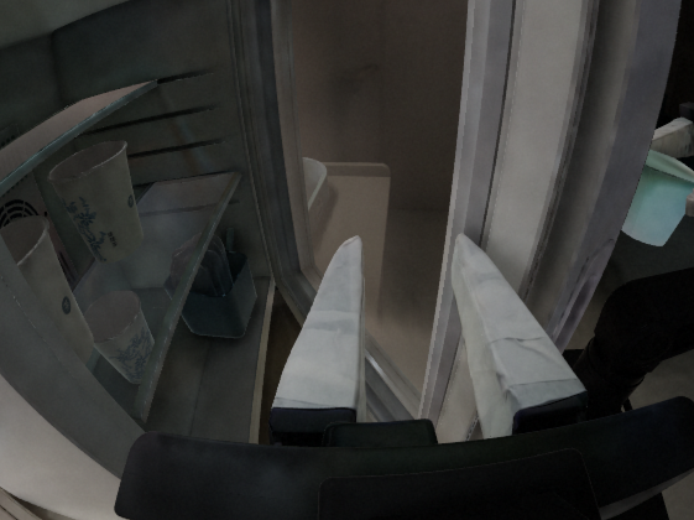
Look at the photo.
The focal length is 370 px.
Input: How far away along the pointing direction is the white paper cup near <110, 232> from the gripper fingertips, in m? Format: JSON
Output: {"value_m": 0.11}
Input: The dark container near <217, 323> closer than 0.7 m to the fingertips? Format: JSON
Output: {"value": true}
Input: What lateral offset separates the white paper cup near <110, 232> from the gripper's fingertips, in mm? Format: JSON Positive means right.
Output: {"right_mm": -221}
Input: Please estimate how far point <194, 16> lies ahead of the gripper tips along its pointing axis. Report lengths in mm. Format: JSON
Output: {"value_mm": 266}
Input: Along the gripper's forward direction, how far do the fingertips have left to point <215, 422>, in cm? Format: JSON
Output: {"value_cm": 5}
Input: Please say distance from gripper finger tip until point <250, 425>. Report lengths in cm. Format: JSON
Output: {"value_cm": 28}
